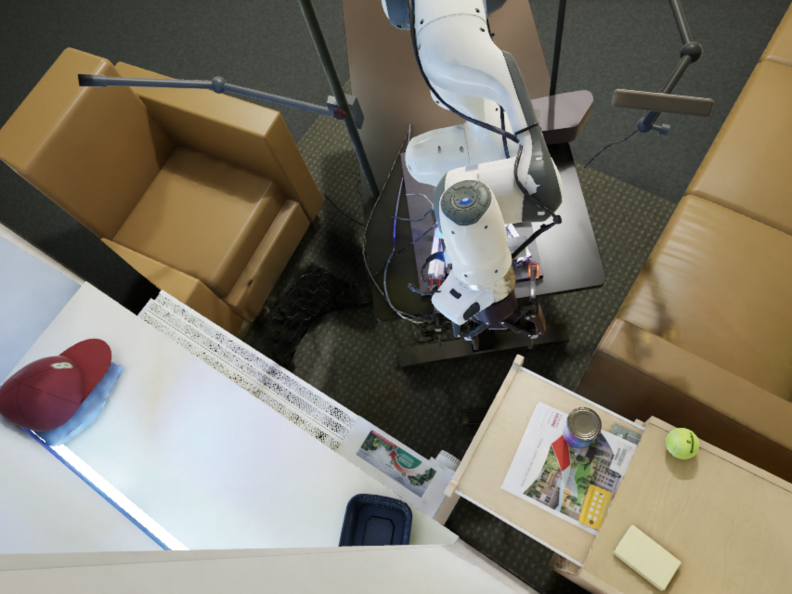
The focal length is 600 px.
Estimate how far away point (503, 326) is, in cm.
99.4
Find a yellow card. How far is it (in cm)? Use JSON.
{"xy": [592, 510], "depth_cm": 135.9}
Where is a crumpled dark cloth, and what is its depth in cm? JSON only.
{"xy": [312, 305], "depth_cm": 244.5}
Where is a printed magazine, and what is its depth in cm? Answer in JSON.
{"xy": [563, 476], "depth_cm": 140.1}
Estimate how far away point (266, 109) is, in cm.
199.7
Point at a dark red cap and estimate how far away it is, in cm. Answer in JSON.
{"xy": [69, 372], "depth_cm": 151.2}
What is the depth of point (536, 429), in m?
1.45
